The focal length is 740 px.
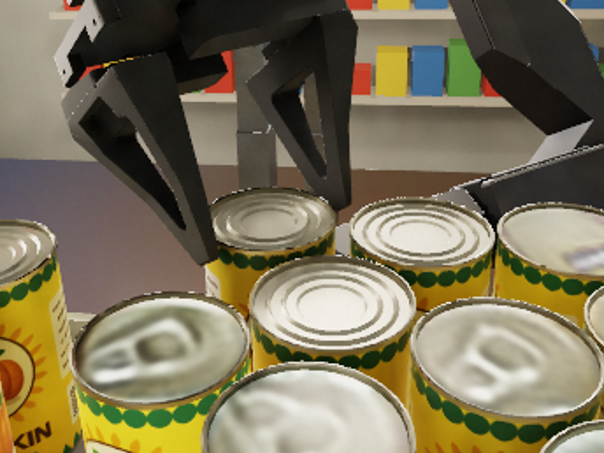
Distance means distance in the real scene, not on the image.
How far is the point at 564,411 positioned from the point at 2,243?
20.7cm

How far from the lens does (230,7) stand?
0.266 metres

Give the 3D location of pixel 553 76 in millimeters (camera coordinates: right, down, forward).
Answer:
(249, -150, 730)

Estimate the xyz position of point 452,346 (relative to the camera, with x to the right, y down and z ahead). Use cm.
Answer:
(4.4, 3.5, 22.8)

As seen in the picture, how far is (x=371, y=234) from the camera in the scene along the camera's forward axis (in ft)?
0.946

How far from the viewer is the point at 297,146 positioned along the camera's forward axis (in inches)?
12.66

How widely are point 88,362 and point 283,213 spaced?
0.363 feet

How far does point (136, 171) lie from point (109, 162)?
0.011 metres

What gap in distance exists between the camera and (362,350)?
0.225 meters

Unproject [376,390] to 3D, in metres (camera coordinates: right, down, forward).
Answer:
(0.020, 0.044, 0.211)

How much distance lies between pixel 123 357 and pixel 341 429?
70 mm

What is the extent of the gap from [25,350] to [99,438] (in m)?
0.071

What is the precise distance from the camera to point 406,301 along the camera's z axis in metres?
0.250

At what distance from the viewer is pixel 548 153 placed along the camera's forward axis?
30.60 inches

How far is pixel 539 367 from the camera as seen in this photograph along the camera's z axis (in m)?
0.220

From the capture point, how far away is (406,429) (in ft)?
0.652

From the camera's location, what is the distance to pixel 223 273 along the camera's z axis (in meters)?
0.286
